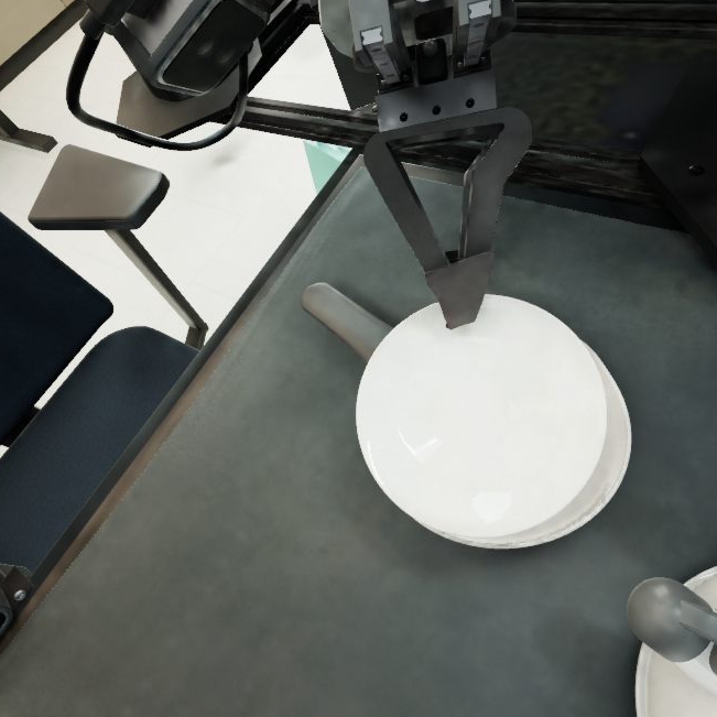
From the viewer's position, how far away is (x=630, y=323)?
263 mm

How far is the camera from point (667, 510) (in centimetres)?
21.3

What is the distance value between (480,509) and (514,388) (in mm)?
52

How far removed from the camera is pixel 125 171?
610 mm

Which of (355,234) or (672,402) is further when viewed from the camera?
(355,234)

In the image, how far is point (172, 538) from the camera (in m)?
0.27

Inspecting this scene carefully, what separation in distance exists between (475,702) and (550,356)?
5.94 inches

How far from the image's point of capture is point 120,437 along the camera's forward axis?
68.4cm

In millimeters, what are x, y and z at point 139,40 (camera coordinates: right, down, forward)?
(-78, -113, 176)

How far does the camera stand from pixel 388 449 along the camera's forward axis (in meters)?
0.20

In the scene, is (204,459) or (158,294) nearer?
(204,459)

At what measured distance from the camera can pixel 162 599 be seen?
0.843 ft

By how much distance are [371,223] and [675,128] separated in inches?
7.63

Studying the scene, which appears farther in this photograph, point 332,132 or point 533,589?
point 332,132

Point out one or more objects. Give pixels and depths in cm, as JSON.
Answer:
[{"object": "white dish", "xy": [528, 389], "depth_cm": 19.5}]

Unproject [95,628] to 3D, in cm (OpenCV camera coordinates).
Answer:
(-14.6, 15.0, 25.9)

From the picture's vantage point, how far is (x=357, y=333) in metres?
0.27

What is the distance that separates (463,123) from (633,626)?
0.558ft
